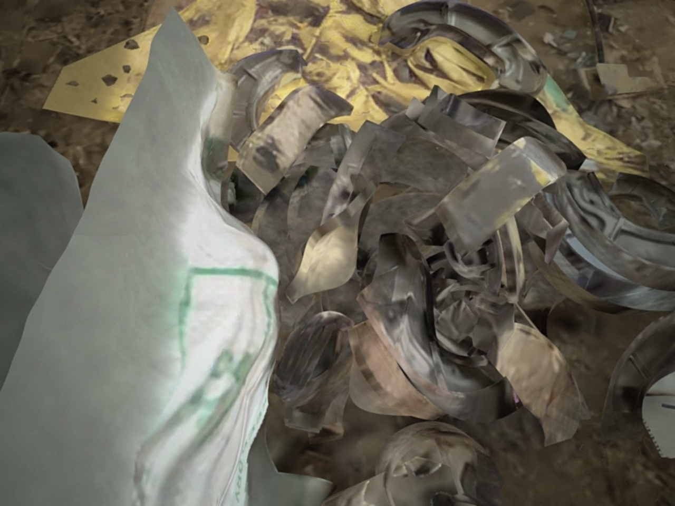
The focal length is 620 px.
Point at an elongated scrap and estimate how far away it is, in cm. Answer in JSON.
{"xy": [341, 220], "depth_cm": 32.1}
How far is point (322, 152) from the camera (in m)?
0.411
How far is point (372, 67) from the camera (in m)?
0.613
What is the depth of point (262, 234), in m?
0.437
